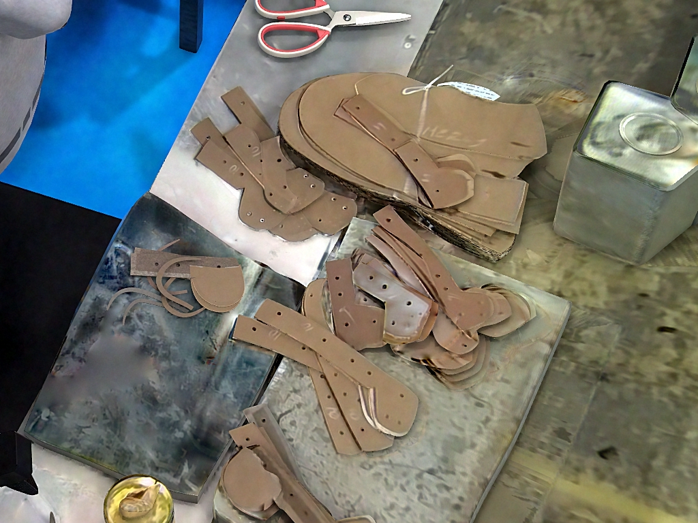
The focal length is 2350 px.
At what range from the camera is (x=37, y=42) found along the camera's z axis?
2.62 metres

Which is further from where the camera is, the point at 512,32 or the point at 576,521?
the point at 512,32

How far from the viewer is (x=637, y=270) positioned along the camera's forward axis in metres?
3.11

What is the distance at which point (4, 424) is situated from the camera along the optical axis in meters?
3.42

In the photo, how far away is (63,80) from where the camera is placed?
4.02m

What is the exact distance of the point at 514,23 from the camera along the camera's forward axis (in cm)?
326.5

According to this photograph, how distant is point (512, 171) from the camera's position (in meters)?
3.10

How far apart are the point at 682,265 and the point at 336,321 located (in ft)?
1.58

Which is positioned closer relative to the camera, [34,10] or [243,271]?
[34,10]

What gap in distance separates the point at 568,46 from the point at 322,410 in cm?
66.8

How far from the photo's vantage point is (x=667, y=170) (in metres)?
2.92

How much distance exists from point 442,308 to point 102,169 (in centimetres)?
112.2

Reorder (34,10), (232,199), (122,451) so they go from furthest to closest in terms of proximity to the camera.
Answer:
(232,199), (122,451), (34,10)

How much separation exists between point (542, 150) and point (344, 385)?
43.4cm

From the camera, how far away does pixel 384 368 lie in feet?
9.76

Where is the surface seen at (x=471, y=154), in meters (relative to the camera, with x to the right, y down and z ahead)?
(0.161, -0.141, 3.097)

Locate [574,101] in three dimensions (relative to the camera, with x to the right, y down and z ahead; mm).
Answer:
(310, -220, 3217)
